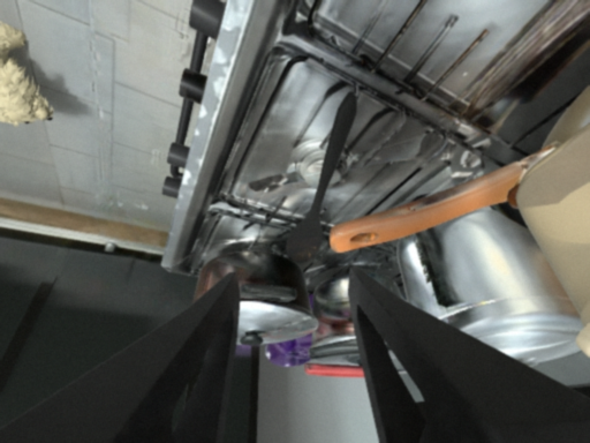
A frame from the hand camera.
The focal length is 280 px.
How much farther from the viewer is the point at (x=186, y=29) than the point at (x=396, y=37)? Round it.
Around 79 centimeters.
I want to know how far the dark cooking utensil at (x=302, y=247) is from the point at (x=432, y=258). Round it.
Around 19 centimeters.
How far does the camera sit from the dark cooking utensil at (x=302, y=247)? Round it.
Around 46 centimeters.
